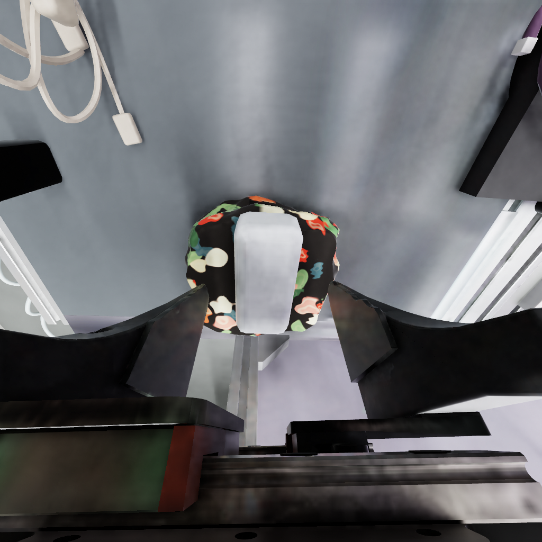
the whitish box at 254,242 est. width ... 3.8 centimetres
